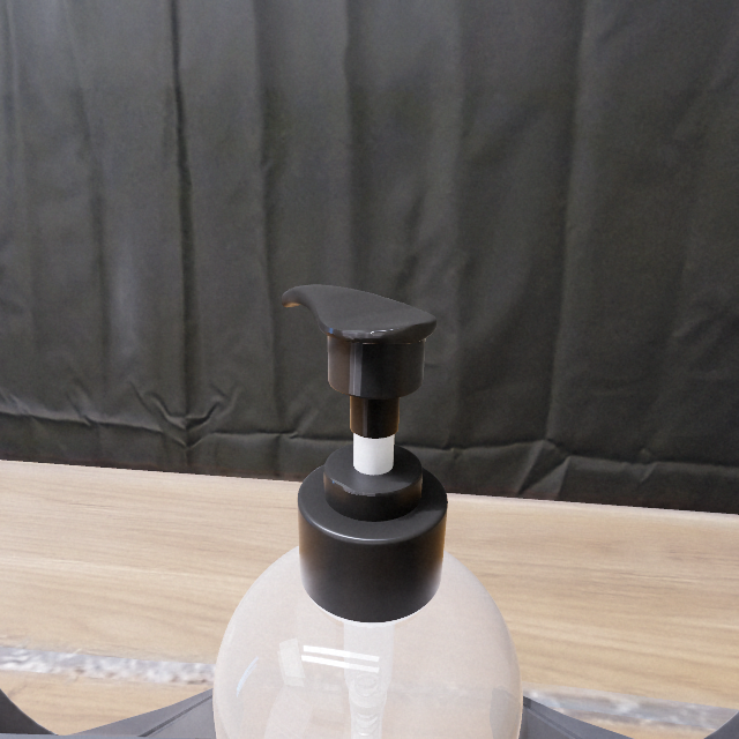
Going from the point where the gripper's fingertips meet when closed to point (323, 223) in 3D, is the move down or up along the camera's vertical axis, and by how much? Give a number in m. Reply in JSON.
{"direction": "up", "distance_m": 0.236}

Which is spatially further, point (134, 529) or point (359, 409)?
point (134, 529)

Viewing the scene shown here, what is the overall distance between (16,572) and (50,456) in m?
0.232

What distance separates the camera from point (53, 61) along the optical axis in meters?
0.521

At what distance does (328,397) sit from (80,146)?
1.223ft

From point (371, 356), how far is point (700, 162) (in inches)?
20.43

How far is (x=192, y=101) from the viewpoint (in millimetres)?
517

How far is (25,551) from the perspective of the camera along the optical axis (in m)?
0.463

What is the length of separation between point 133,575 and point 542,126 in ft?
1.736

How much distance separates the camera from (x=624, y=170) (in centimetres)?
48.1

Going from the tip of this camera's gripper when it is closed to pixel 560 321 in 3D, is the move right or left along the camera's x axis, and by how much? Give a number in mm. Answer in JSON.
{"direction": "right", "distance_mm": 193}

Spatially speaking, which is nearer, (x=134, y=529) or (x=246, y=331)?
(x=134, y=529)

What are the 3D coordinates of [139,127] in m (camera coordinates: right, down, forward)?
(-0.231, -0.242, 0.523)

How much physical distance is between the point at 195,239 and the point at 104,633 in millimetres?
370

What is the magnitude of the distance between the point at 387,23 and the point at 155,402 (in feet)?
1.485

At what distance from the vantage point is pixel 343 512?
3.85 inches

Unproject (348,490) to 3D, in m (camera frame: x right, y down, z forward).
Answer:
(-0.004, 0.022, 0.096)

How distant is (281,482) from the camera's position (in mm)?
593

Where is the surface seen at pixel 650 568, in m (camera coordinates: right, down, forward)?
(0.246, 0.174, 0.456)

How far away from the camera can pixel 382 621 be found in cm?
9.8

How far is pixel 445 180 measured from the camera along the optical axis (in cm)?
49.9

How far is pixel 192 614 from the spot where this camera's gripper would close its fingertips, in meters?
0.300

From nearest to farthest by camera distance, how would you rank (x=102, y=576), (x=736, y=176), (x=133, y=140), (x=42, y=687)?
1. (x=42, y=687)
2. (x=102, y=576)
3. (x=736, y=176)
4. (x=133, y=140)

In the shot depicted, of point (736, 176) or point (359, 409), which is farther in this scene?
point (736, 176)

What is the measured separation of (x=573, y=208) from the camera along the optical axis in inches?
19.39

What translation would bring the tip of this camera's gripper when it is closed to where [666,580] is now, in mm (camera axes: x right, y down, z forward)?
(254, 90, 301)

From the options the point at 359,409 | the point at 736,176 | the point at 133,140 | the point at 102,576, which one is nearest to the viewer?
the point at 359,409
